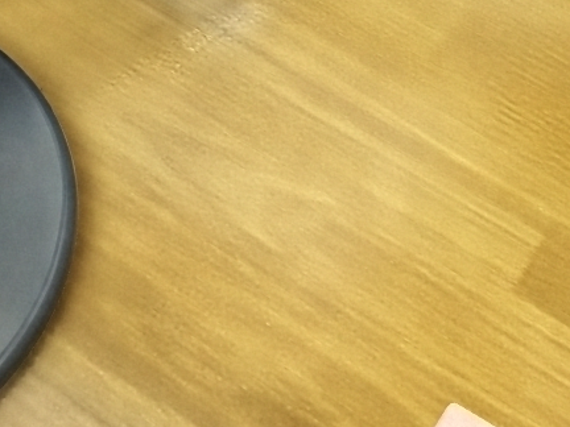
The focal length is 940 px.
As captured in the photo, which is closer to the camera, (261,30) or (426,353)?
(426,353)

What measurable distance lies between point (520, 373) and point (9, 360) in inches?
5.30

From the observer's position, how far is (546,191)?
0.895ft

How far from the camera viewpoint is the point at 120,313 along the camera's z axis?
0.26m

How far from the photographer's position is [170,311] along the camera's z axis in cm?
25.7

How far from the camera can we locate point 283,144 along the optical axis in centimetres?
28.0

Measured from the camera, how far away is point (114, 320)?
0.26 meters

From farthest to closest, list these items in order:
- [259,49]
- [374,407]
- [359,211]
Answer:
[259,49] → [359,211] → [374,407]

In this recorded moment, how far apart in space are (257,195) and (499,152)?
73mm

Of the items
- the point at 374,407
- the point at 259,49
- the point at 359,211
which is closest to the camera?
the point at 374,407

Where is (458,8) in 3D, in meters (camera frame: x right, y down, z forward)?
(0.056, -0.066, 0.302)

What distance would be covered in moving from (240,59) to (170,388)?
0.10 m

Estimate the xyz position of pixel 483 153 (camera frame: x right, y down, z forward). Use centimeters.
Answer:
(5.9, -1.8, 27.8)

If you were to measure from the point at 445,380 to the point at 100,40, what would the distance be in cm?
14.9

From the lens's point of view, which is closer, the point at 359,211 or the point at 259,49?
the point at 359,211

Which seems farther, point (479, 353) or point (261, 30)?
point (261, 30)

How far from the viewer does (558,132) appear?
281 millimetres

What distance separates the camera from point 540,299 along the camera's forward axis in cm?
25.8

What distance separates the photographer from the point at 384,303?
258 millimetres

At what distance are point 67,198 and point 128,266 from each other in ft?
0.08

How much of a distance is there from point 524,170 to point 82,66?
0.452ft

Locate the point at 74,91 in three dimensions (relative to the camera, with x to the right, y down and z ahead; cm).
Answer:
(-6.4, -3.7, 28.9)

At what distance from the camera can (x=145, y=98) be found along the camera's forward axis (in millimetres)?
288
